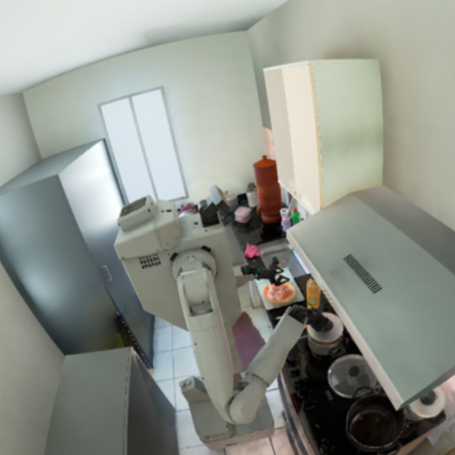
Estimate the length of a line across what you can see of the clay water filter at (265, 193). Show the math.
True size: about 21.3 cm
Edge pixels: (256, 194), (281, 192)
Size in the image = sqrt((281 - 256)^2 + (194 - 192)^2) = 25 px
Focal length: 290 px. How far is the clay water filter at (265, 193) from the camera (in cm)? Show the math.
Distance = focal length * true size / size in the image = 290 * 21.3 / 25 = 247.1 cm
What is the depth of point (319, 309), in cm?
112.3
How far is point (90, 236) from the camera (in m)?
1.801
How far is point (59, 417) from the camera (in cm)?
111.9
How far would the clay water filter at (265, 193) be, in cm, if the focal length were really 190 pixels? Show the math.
Distance = focal length * true size / size in the image = 190 * 21.3 / 25 = 161.9 cm
